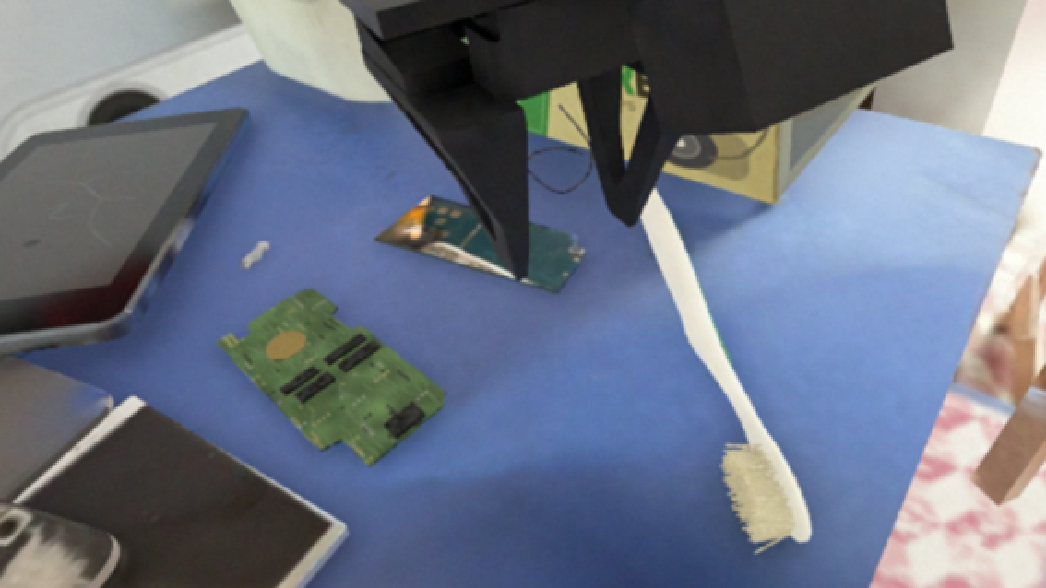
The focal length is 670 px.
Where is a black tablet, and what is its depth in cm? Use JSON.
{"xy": [72, 194], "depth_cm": 34.1}
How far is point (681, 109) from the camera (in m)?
0.107
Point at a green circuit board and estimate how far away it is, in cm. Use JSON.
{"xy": [384, 395], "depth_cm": 23.9}
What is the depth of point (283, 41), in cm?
43.5
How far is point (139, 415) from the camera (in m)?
0.237
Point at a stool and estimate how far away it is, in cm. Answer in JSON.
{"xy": [1034, 419], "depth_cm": 92.7}
